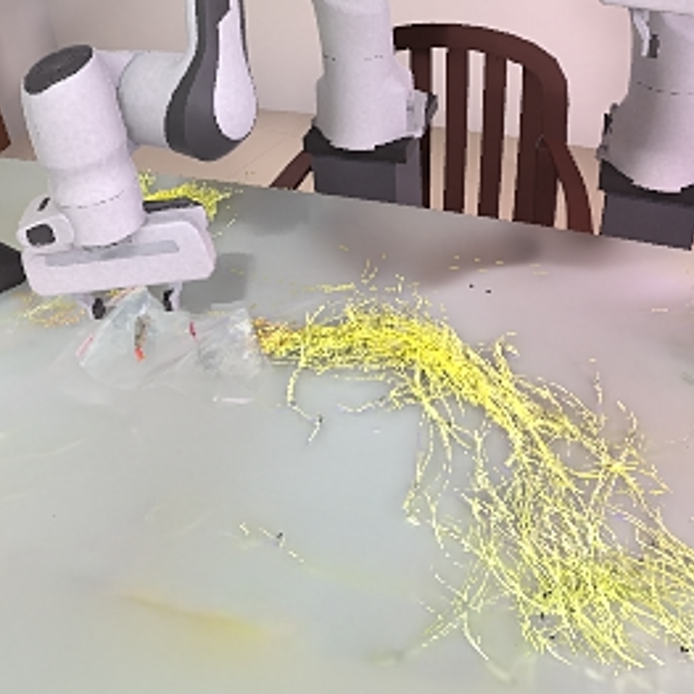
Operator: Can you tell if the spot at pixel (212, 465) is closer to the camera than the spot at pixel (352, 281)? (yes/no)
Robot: Yes
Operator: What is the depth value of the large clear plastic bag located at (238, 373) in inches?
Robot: 27.9 inches
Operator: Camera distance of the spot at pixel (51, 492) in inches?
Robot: 25.2 inches
